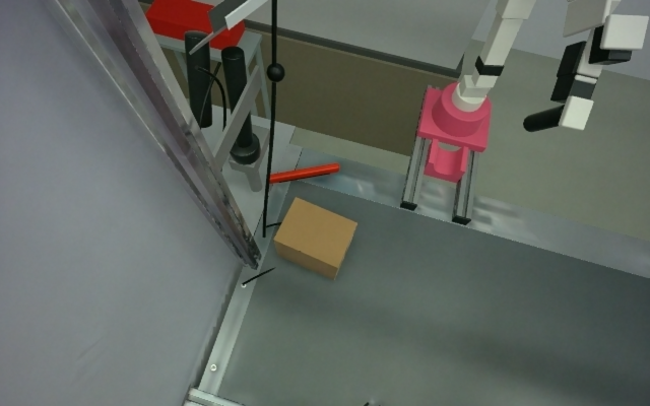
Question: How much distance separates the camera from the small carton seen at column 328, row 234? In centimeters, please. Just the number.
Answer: 59.7

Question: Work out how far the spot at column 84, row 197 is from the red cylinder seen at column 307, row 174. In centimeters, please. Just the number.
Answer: 50.2

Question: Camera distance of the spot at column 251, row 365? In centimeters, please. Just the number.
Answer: 60.4

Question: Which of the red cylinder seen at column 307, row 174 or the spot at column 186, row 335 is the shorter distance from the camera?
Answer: spot at column 186, row 335

